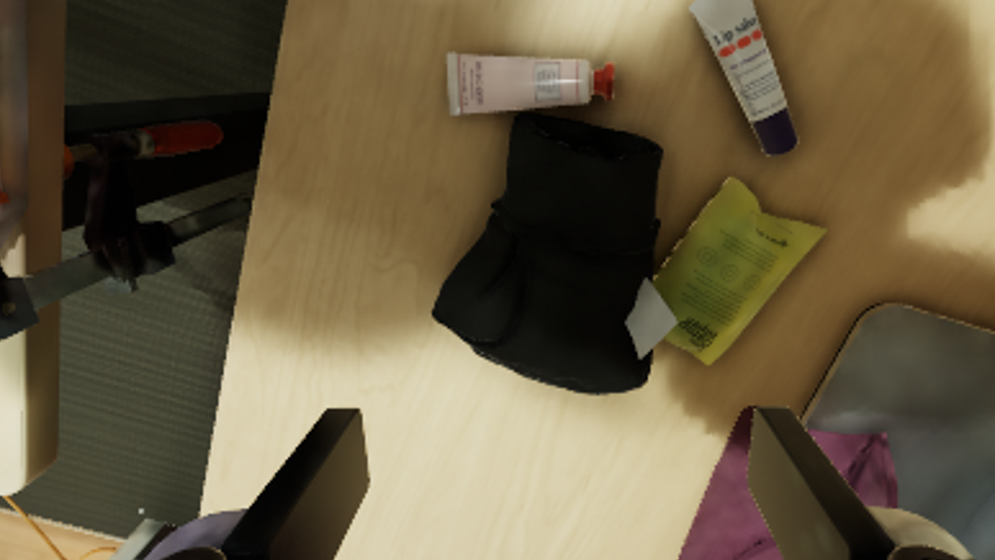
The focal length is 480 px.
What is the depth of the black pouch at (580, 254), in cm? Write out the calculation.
True span ~ 13.5 cm
Opposite edges: (527, 379), (633, 133)
Apparent span = sqrt((633 - 527)**2 + (379 - 133)**2) = 268 px
Depth = focal length * true span / apparent span = 480 * 13.5 / 268 = 24.2 cm
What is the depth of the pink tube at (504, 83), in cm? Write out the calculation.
True span ~ 7.2 cm
Opposite edges: (448, 83), (593, 83)
Apparent span = 593 - 448 = 145 px
Depth = focal length * true span / apparent span = 480 * 7.2 / 145 = 23.8 cm
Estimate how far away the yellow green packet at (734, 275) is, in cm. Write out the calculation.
True span ~ 5.9 cm
Opposite edges: (684, 234), (765, 300)
Apparent span = sqrt((765 - 684)**2 + (300 - 234)**2) = 104 px
Depth = focal length * true span / apparent span = 480 * 5.9 / 104 = 27.2 cm
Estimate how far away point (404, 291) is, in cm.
27.9
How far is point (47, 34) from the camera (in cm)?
24.8
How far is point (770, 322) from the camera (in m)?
0.284
